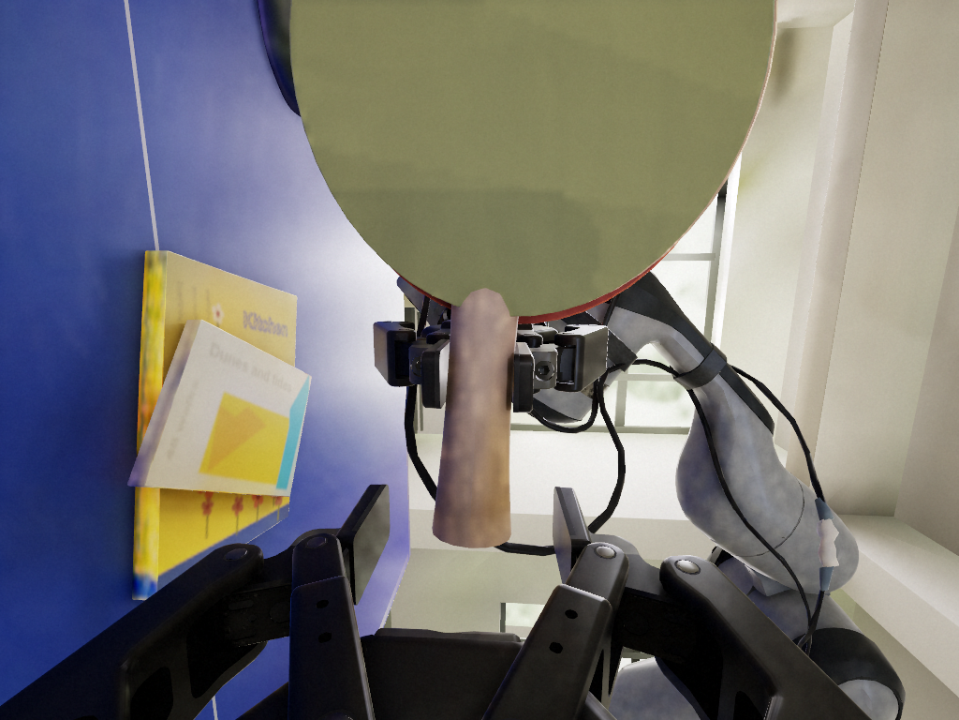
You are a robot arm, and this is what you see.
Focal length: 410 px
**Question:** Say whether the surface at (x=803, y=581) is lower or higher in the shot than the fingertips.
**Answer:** lower

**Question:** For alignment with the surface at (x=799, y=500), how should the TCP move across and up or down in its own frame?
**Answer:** 305 millimetres to the right; 115 millimetres down

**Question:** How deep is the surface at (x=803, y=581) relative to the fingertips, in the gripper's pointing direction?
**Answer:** 246 millimetres

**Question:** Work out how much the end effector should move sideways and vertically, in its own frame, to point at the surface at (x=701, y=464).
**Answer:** 218 millimetres to the right; 88 millimetres down

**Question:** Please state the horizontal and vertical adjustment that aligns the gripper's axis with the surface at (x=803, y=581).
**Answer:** 318 millimetres to the right; 202 millimetres down

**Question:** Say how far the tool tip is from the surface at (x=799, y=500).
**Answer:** 408 millimetres

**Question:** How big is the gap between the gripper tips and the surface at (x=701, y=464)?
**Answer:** 353 millimetres

